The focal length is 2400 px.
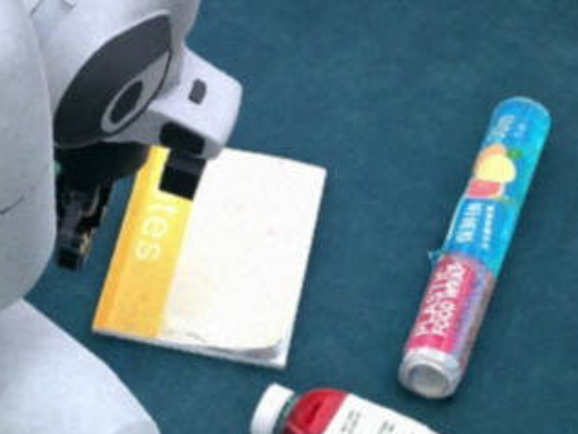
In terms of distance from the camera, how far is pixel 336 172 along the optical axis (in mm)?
1929

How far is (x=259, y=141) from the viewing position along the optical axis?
194.4cm

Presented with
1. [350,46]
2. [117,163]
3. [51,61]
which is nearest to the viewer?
[51,61]

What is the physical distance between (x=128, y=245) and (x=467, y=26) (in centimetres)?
40.2

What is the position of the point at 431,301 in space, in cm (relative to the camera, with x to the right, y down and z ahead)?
(10.6, 6.3, 179.4)

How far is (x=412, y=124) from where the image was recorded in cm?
197.6

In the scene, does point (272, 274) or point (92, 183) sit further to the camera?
point (272, 274)

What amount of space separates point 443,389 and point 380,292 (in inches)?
4.45

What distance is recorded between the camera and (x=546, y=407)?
1.785 meters

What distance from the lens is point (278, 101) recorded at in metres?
1.978

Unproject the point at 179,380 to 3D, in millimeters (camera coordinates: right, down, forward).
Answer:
(-80, 120, 1765)

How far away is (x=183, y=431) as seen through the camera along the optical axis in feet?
5.686

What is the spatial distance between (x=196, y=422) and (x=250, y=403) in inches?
1.75

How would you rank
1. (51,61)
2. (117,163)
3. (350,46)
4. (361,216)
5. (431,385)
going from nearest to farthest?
(51,61) → (117,163) → (431,385) → (361,216) → (350,46)

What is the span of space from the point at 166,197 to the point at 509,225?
268 mm

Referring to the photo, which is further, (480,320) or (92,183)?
(480,320)

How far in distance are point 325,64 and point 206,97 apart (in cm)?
40.9

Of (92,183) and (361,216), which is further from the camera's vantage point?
(361,216)

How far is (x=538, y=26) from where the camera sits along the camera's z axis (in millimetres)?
2076

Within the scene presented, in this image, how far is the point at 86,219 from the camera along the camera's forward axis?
5.588 feet

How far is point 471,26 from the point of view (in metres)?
2.067

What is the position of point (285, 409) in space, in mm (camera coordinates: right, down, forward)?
(-3, 136, 1695)

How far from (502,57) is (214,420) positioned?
0.475 metres
